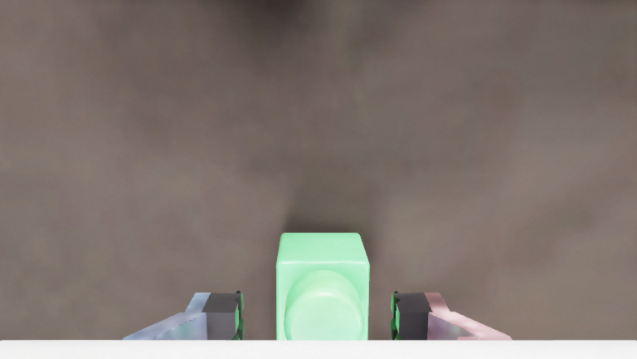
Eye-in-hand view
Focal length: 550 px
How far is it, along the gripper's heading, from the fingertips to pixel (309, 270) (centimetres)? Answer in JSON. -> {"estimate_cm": 1.3}
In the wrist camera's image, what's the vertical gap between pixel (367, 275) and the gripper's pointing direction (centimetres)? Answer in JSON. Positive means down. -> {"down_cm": -0.8}
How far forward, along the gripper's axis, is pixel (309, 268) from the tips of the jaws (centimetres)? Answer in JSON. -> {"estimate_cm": 1.3}
